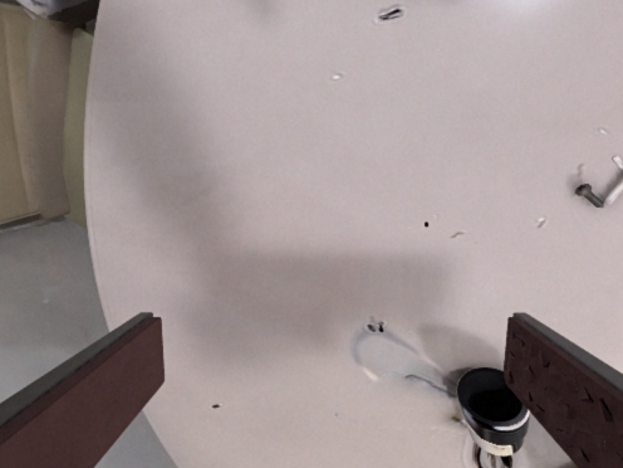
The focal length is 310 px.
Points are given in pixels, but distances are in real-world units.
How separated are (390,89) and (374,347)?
18.9cm

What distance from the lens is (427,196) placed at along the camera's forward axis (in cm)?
18.9

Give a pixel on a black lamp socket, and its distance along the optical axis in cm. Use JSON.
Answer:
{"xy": [476, 388], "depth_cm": 22.9}

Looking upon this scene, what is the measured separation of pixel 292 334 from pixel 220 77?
0.20 m

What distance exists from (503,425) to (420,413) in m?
0.08

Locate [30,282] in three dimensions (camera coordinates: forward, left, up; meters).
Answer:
(0.733, 0.599, -0.099)

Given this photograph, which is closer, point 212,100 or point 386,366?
point 212,100

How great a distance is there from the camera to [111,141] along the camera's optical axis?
24.3 centimetres

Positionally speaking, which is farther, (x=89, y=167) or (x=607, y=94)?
(x=89, y=167)

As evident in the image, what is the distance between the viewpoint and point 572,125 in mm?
151

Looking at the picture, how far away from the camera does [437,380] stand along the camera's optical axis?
246 mm

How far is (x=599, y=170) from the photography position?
15.5 cm

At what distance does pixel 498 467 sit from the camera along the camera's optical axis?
0.26 m

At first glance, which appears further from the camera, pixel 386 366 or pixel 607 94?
pixel 386 366

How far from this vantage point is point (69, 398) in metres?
0.06

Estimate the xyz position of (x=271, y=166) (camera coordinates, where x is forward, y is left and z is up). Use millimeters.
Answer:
(212, 25, 47)

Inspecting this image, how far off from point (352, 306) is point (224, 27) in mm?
205

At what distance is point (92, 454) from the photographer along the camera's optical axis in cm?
6.7
